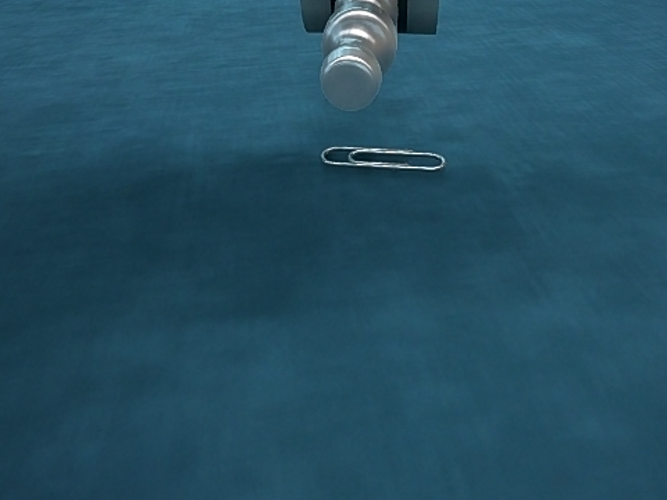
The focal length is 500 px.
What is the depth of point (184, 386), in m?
0.069
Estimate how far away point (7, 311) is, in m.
0.080
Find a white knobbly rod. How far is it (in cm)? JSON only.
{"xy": [353, 39], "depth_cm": 6.5}
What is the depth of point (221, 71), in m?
0.154
